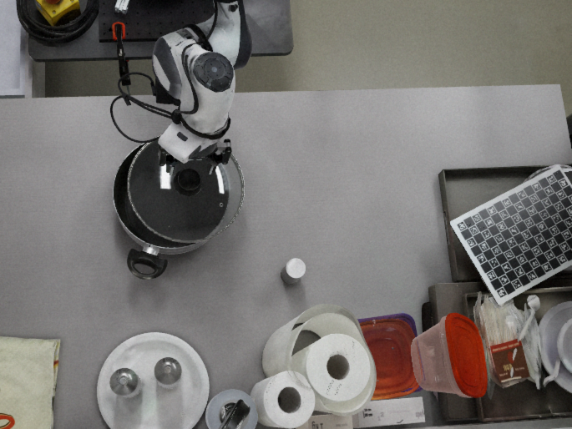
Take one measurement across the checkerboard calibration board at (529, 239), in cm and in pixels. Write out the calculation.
True span ≈ 19.7 cm
Opposite edges: (504, 193), (550, 276)
Span in the image = √((550 − 504)² + (276 − 193)²) = 95 px
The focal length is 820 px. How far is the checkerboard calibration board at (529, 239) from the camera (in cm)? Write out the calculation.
Depth = focal length × true span / span in the image = 820 × 19.7 / 95 = 170.0 cm
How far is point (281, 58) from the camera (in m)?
2.90
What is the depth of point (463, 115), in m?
1.91
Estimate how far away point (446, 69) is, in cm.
294.9
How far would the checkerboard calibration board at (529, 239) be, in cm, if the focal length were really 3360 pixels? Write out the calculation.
Depth = focal length × true span / span in the image = 3360 × 19.7 / 95 = 696.8 cm
